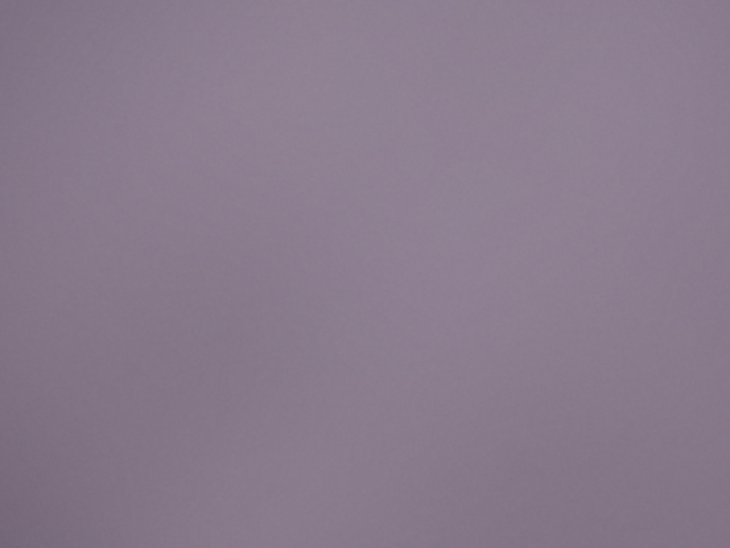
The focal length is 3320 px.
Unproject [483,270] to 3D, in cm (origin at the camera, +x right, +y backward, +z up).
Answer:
(4.2, -118.1, 0.1)

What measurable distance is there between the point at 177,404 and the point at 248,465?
3.8 cm

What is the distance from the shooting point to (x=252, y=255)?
3.842 feet

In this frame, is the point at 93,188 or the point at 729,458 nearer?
the point at 93,188

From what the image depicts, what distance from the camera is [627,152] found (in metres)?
1.160

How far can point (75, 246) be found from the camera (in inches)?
45.82

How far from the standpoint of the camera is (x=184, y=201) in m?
1.157

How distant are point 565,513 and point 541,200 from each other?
0.138 meters

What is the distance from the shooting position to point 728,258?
118.6cm

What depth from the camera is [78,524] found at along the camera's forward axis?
1.228 metres

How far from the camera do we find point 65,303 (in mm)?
1176

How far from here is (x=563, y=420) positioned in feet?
3.998

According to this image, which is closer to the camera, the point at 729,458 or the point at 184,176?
the point at 184,176

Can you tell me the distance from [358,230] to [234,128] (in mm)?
61

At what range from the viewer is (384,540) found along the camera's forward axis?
4.075ft

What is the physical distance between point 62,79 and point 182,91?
41 millimetres

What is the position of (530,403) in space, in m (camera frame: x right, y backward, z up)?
(0.060, -1.214, -0.047)

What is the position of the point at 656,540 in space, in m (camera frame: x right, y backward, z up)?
(0.110, -1.251, -0.101)

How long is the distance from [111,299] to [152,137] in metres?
0.067

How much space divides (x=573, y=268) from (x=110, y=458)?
18.3 centimetres
